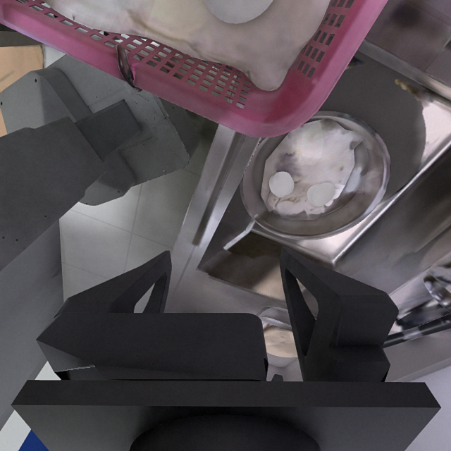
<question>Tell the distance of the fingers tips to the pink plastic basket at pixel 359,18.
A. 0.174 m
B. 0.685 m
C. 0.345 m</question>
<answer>A.</answer>
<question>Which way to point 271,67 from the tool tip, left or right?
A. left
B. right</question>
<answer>B.</answer>
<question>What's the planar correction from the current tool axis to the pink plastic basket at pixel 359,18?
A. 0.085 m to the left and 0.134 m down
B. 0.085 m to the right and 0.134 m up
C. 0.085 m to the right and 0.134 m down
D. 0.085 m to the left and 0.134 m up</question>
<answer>B.</answer>
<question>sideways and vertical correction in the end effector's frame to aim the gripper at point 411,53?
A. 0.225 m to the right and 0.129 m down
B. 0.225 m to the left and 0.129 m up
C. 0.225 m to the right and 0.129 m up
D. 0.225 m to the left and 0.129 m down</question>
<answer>C.</answer>
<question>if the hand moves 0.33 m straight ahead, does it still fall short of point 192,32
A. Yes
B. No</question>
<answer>B.</answer>
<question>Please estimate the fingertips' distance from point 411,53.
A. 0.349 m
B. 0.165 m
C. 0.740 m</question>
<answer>A.</answer>
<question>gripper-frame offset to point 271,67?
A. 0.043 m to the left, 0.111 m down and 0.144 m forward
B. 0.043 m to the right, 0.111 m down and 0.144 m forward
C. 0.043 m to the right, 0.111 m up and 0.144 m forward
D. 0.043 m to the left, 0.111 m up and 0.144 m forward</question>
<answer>C.</answer>
